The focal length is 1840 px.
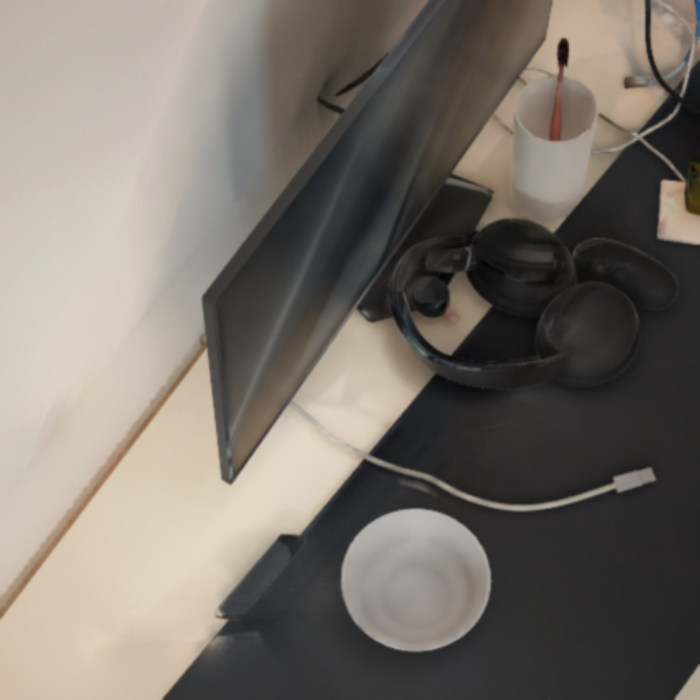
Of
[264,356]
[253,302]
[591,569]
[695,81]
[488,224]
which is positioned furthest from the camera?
[695,81]

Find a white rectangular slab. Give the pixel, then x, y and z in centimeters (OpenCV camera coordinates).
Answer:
[680, 219], at (31.2, -12.3, 173.6)

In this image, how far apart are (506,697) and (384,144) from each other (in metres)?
0.471

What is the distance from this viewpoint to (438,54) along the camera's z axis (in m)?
1.482

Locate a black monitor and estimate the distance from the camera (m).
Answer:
(342,211), 1.467 m

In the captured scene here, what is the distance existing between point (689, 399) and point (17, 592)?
0.621m

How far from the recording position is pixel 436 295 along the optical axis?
1.681 meters

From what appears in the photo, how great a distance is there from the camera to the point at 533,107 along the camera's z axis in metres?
1.691

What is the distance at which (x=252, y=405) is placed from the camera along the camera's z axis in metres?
1.514

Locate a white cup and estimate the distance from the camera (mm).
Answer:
(558, 181), 1684 mm

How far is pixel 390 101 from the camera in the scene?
1.435 metres

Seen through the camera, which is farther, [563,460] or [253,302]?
[563,460]

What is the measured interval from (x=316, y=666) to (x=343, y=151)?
1.469 ft

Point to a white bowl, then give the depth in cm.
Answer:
[413,574], 157.9 cm

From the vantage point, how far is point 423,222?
1744 mm

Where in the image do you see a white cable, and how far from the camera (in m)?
(624, 481), 1.614 m

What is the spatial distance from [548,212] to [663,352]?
17.3 cm

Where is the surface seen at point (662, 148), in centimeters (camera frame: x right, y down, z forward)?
(30.3, -19.5, 178.1)

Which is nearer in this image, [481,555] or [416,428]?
[481,555]

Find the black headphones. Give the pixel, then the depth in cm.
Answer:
(606, 321), 164.5 cm

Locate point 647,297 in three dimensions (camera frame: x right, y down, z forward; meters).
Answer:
(0.272, -0.048, 1.679)

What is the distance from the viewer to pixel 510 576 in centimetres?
158.4

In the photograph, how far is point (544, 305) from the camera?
1683 millimetres
